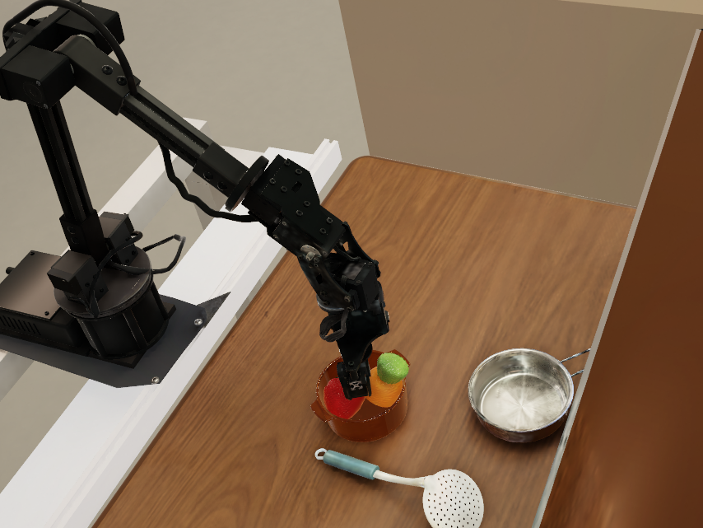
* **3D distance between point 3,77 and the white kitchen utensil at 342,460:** 0.437 m
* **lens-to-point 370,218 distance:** 1.159 m
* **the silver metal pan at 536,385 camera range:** 0.947 m
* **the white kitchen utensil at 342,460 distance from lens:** 0.909 m
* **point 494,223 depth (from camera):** 1.117 m
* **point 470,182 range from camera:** 1.174 m
